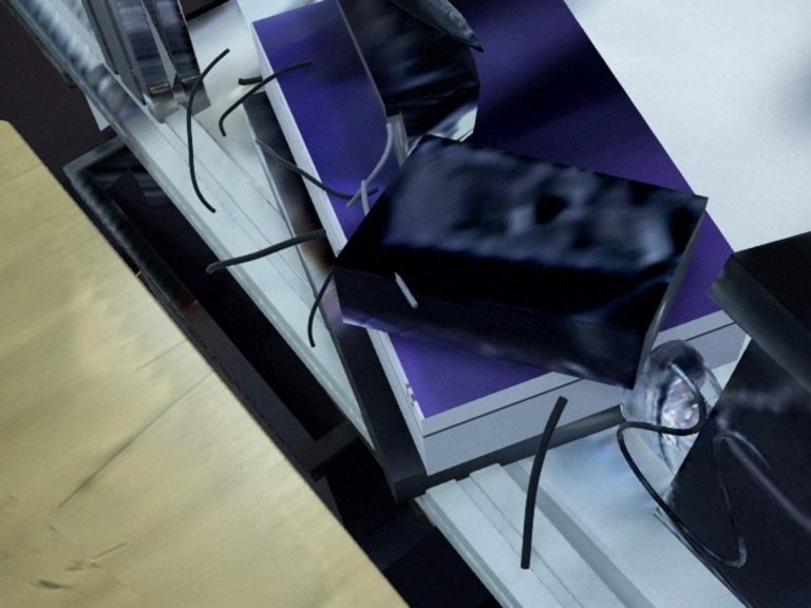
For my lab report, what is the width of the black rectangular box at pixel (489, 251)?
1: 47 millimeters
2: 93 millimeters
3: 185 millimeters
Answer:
2
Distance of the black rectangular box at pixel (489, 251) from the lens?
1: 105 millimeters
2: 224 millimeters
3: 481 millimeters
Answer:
3
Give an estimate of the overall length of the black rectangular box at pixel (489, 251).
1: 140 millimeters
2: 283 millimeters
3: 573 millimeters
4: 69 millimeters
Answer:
1
